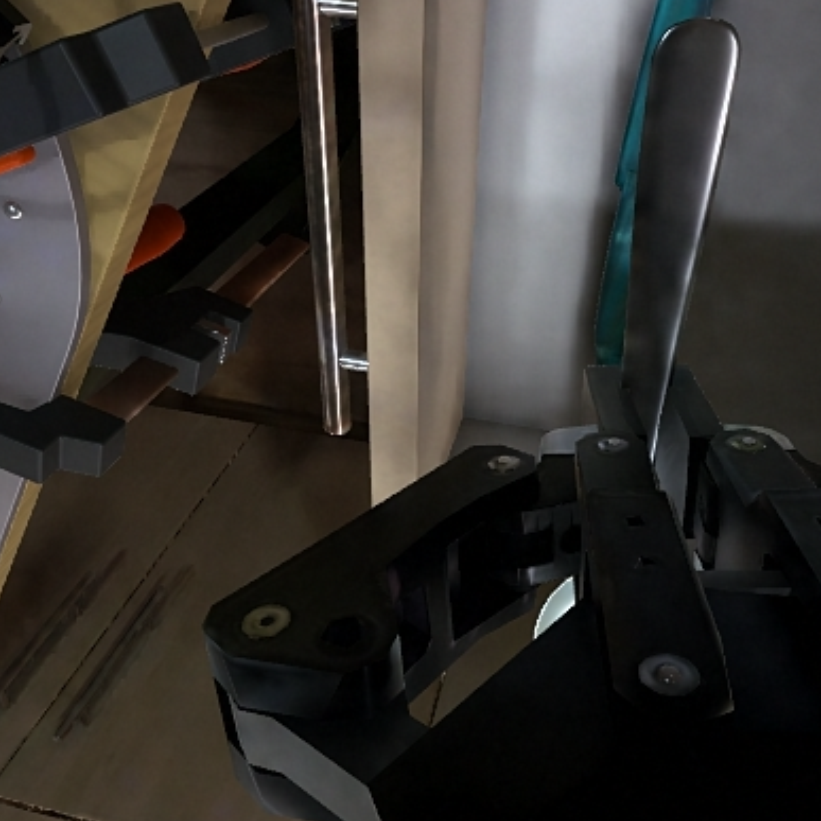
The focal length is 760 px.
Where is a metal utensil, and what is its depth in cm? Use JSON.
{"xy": [692, 143], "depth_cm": 12.1}
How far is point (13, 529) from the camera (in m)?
0.38
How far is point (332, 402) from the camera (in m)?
0.33
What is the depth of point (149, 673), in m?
0.87
